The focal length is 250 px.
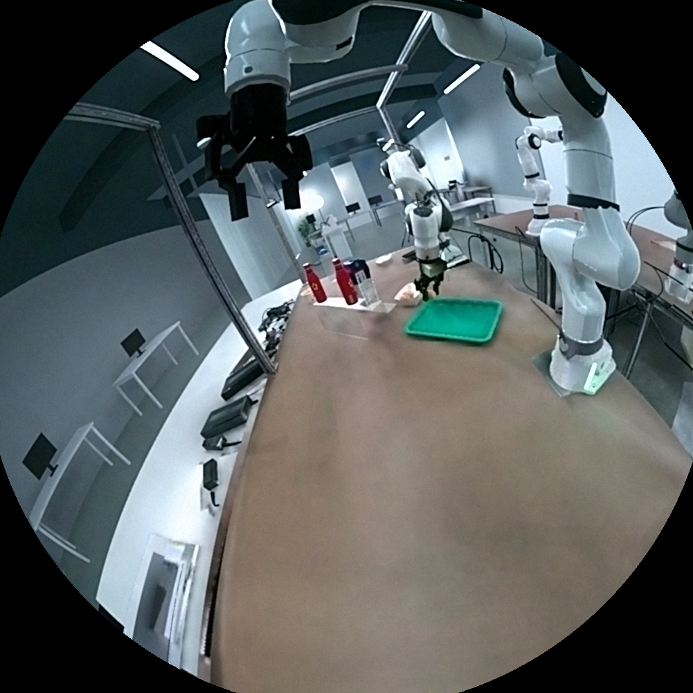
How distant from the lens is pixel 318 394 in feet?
2.746

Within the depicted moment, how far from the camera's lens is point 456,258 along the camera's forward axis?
1.280 m

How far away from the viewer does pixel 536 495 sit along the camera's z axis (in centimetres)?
32.2

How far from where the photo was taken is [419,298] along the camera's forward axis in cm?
109.8

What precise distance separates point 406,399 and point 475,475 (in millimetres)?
297

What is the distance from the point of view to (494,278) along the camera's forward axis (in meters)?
1.021

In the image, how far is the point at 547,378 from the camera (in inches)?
19.92

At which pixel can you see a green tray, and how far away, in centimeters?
[452,311], 92.7 centimeters

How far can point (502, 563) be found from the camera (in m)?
0.253

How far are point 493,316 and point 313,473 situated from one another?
2.572ft

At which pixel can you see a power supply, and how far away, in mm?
(221,415), 898 mm

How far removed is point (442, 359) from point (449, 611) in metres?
0.671

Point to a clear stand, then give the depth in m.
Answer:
[338, 322], 1.079 m

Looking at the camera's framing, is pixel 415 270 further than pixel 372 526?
Yes

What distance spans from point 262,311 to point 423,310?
146.7 centimetres

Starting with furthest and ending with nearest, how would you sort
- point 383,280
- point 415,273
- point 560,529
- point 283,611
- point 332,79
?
point 383,280
point 415,273
point 332,79
point 283,611
point 560,529

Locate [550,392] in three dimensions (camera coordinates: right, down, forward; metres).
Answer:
(0.511, 0.115, 0.478)

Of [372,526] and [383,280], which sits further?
[383,280]

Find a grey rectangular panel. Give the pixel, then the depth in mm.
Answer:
(172, 568), 394 mm

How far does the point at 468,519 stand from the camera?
1.162 ft

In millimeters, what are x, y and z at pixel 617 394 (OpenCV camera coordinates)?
(676, 121, 351)
